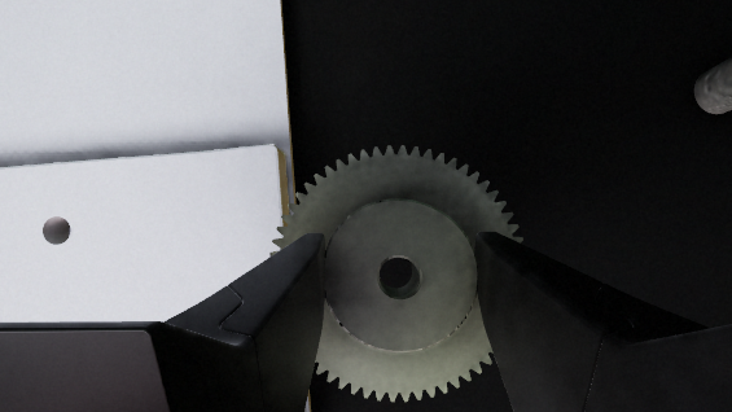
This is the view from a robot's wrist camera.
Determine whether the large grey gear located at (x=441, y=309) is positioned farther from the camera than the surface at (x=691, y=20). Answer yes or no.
No

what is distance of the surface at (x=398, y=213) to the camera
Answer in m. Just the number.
0.110

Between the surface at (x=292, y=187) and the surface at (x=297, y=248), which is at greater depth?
surface at (x=292, y=187)

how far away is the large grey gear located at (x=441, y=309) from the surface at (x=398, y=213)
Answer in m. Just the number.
0.023

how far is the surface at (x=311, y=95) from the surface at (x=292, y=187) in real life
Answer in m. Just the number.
0.036

